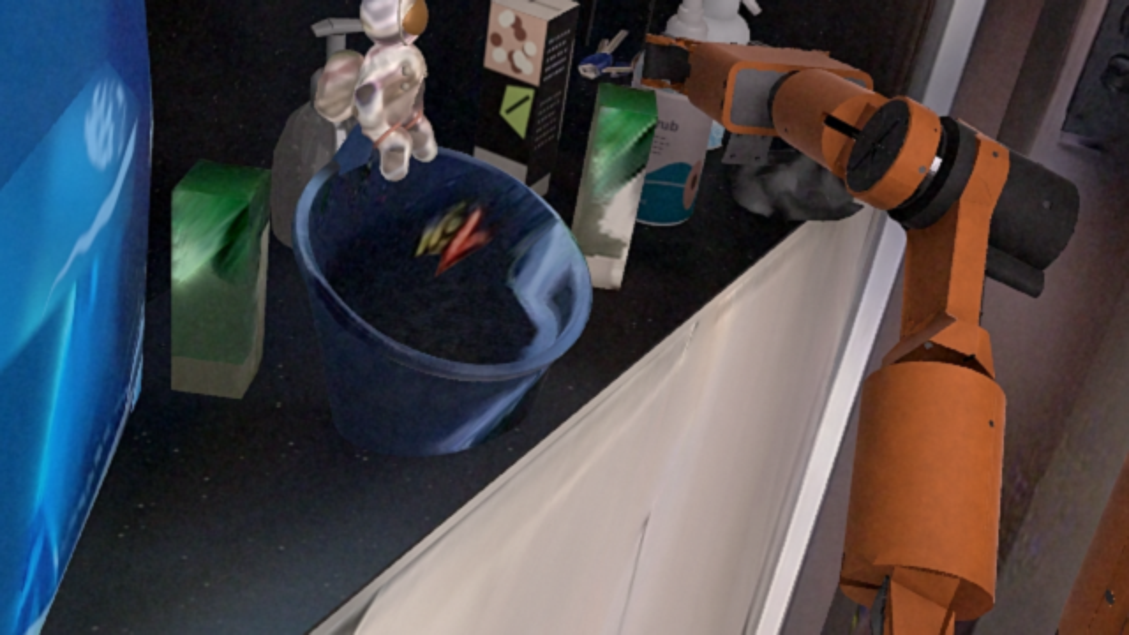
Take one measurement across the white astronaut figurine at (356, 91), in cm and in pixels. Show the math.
True span ≈ 6.0 cm
Endpoints: (315, 95), (424, 87)
Span in the image = √((424 − 315)² + (95 − 87)²) = 109 px
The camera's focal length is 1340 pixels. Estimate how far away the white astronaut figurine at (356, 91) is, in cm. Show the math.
Distance from the camera = focal length × true span ÷ span in the image = 1340 × 6.0 ÷ 109 = 73.8 cm
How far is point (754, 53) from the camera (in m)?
0.768
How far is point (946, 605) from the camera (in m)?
0.509
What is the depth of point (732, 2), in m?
1.095
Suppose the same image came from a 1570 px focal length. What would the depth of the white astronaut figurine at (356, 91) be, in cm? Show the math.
Distance from the camera = focal length × true span ÷ span in the image = 1570 × 6.0 ÷ 109 = 86.4 cm
